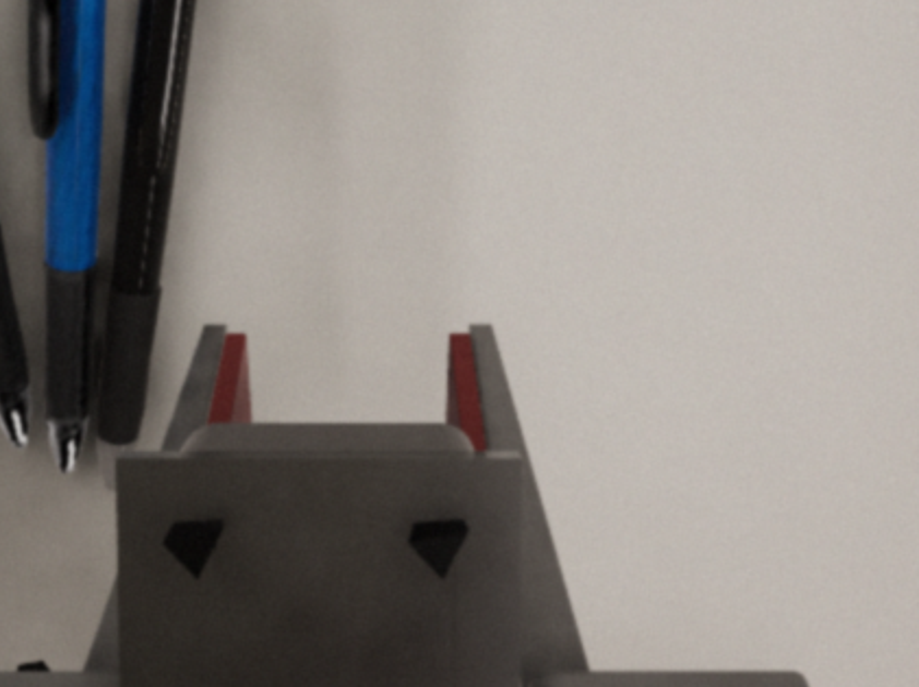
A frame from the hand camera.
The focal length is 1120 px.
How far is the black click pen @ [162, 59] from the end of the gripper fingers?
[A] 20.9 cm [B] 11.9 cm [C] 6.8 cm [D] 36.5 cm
C
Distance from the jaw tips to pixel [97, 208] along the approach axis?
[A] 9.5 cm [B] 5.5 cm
B
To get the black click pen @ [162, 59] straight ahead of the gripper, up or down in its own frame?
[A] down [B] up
B
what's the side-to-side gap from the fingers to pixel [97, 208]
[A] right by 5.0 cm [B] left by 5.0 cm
B
